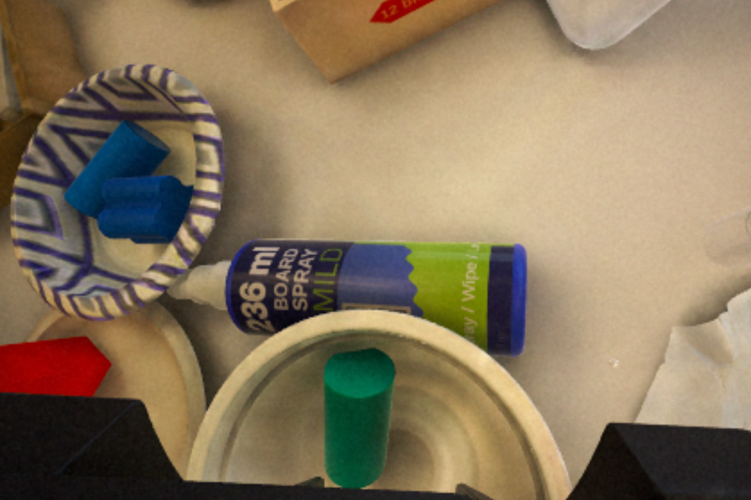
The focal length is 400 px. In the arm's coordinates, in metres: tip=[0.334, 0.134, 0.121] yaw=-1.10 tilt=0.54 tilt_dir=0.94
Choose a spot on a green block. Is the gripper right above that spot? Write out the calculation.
Green block: at (355, 391)
Going straight down, the gripper lands at: (425, 442)
Error right in the image ~ -0.018 m
Error up in the image ~ 0.031 m
Image right, in the arm's axes = (cos(yaw), sin(yaw)) = (cos(-1.10), sin(-1.10)) = (0.454, -0.891)
Image up, in the arm's axes = (-sin(yaw), cos(yaw)) = (0.891, 0.454)
Move = error right * image right + error up * image up = -0.018 * (0.454, -0.891) + 0.031 * (0.891, 0.454) = (0.019, 0.030) m
Target = tip + move = (0.334, 0.134) + (0.019, 0.030) = (0.353, 0.164) m
Length of the move = sqrt(0.019**2 + 0.030**2) = 0.036 m
Lined up (within 0.02 m)? 0.036 >= 0.02, so no
